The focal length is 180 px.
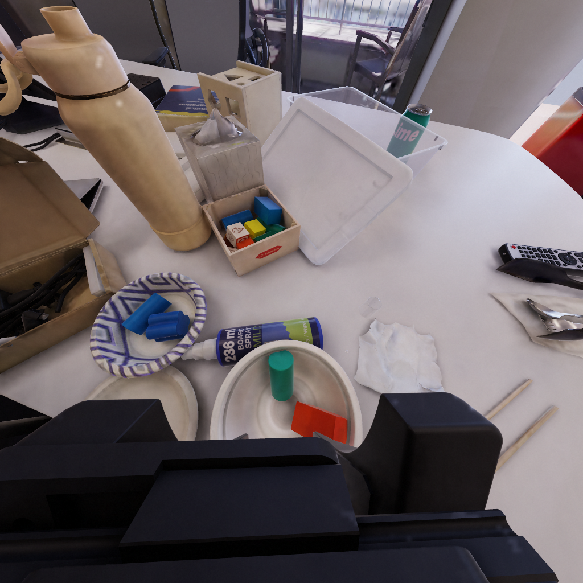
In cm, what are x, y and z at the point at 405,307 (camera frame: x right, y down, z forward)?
(19.7, 2.8, 30.9)

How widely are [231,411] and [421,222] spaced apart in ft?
1.671

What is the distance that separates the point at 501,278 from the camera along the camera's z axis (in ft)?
1.129

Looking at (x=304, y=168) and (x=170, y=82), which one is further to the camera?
(x=170, y=82)

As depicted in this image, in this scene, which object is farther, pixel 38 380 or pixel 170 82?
pixel 170 82

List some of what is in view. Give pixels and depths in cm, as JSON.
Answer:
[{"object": "green block", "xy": [284, 391], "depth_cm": 21.3}, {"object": "water bottle", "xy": [124, 136], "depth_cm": 19.4}, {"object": "paper towel", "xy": [395, 366], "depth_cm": 25.9}, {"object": "white plastic bin lid", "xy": [315, 174], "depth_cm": 35.3}]

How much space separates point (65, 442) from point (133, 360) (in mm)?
284

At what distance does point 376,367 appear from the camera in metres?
0.256

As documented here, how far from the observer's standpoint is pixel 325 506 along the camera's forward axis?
2.4 cm

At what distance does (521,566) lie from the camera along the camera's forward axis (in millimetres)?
23

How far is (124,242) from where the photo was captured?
0.357m

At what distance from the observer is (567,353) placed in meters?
0.281

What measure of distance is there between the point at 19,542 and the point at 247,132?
0.421m

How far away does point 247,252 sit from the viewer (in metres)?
0.288

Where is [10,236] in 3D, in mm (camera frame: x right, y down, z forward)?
(-414, -81, 263)

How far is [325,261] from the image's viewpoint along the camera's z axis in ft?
1.066

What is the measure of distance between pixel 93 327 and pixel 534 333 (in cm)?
66.7

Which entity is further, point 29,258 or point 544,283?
point 544,283
